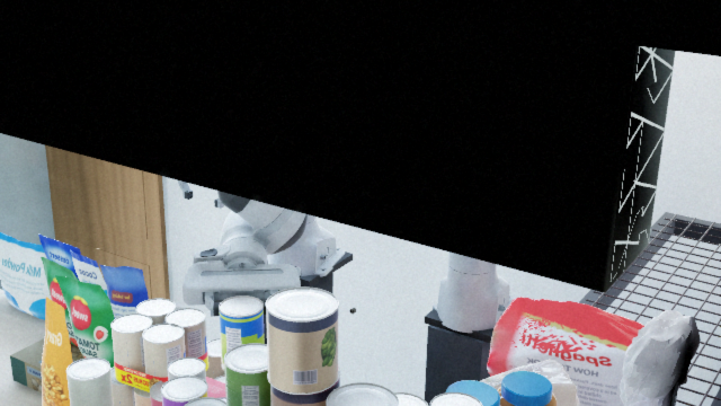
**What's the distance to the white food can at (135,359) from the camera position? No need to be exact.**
Estimated at 174 cm.

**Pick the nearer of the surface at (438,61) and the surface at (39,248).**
It looks like the surface at (438,61) is nearer.

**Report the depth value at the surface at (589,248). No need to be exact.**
The surface at (589,248) sits about 99 cm away.

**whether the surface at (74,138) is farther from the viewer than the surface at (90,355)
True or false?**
false

